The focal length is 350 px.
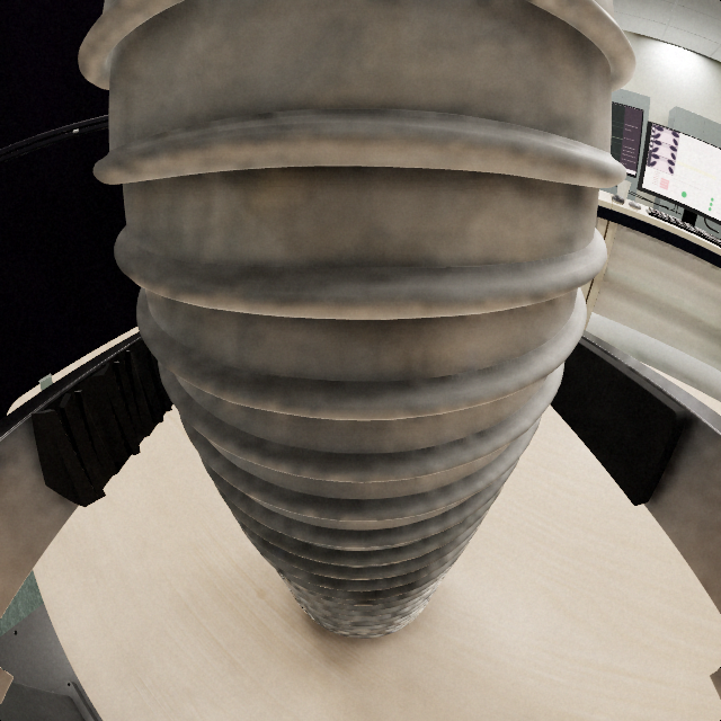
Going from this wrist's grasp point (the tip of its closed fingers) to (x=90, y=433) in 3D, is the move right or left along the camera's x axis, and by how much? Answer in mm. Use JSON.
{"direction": "left", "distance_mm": 48}

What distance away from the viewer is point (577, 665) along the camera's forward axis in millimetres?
122

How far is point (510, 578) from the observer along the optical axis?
0.18 meters

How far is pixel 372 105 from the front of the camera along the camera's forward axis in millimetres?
19

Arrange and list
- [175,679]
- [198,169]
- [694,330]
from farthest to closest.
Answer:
[694,330] > [175,679] > [198,169]

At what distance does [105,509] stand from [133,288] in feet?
4.28

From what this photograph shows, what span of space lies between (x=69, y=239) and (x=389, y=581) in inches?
55.50

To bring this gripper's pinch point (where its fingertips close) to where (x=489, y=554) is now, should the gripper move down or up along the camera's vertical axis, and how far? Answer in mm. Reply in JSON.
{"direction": "down", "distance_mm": 127}

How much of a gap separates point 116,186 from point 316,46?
1.44 meters

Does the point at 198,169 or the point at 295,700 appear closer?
the point at 198,169

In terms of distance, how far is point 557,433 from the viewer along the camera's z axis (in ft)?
0.90

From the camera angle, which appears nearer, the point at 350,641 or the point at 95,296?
the point at 350,641

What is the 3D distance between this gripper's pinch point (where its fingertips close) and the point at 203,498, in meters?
0.21

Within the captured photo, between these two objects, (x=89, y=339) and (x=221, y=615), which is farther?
(x=89, y=339)

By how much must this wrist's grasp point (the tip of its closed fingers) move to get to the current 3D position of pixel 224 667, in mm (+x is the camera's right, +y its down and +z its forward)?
(-77, 174, 50)

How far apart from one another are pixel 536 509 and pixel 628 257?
4.629ft

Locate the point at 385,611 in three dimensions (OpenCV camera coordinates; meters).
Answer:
(0.010, 0.097, 0.111)

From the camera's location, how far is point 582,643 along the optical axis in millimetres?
133

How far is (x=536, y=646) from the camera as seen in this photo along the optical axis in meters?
0.14

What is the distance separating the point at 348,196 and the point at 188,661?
0.24m

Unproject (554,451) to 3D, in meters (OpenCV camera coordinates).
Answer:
(0.164, 0.077, 0.258)

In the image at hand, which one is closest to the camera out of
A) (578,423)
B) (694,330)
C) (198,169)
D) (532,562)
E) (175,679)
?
(198,169)

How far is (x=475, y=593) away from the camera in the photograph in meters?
0.17

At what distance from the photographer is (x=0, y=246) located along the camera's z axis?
699mm

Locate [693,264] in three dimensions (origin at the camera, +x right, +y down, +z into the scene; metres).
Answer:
(1.324, -0.383, 0.908)

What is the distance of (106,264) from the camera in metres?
1.11

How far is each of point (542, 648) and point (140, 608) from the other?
249 mm
